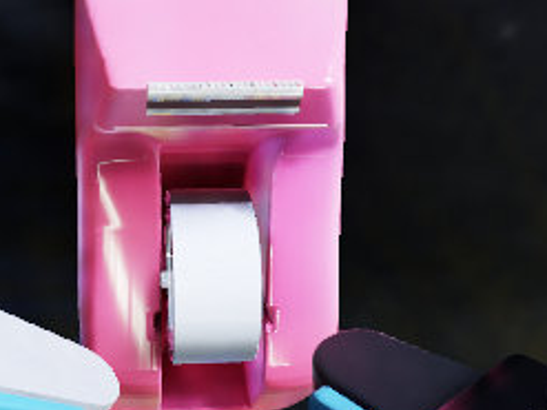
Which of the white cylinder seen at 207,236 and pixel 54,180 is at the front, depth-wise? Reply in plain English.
The closer one is the white cylinder seen at 207,236.
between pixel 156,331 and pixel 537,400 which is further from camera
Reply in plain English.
Pixel 156,331 is the more distant one.
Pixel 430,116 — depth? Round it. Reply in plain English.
Estimated at 17 cm.
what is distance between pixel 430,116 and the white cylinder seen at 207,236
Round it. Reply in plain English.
My estimate is 7 cm.
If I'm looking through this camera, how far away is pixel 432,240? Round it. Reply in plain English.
Somewhere near 20 cm.
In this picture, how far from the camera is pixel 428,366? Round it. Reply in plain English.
Around 12 cm.
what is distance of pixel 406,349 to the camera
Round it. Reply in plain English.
12 cm.
